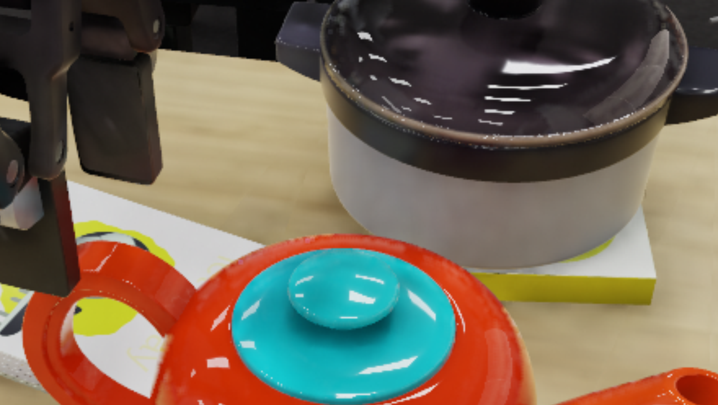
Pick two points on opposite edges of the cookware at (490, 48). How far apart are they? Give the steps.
Real span ~ 12.6 cm
Edge pixels: (320, 48), (688, 48)
Apparent span = 688 - 320 = 368 px
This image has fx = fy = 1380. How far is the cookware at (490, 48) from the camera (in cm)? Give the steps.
Depth = focal length * real span / apparent span = 1380 * 12.6 / 368 = 47.2 cm
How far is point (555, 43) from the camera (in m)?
0.460
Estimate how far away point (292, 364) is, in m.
0.333
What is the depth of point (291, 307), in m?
0.347
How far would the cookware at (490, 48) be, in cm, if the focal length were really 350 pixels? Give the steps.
Depth = focal length * real span / apparent span = 350 * 12.6 / 368 = 12.0 cm
